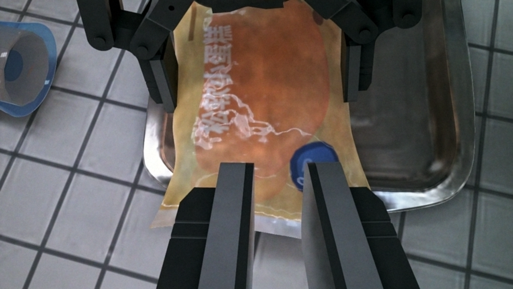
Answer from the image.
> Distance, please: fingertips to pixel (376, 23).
I estimate 14.4 cm.
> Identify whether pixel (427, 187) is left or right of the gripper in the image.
Right, that's it.
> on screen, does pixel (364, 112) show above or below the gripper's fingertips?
Pixel (364, 112) appears above the gripper's fingertips in the photo.
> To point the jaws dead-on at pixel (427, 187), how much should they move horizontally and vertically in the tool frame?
Move the gripper 8.7 cm to the right and 8.8 cm down.
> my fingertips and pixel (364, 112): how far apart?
About 20.8 cm.
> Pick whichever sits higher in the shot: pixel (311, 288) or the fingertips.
The fingertips are higher in the shot.
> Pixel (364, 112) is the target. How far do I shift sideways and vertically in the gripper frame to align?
In gripper coordinates, pointing the fingers straight at pixel (364, 112) calls for a shift of 6.0 cm to the right and 6.7 cm down.
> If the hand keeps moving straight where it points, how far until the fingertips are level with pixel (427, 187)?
Pixel (427, 187) is 14.0 cm ahead.
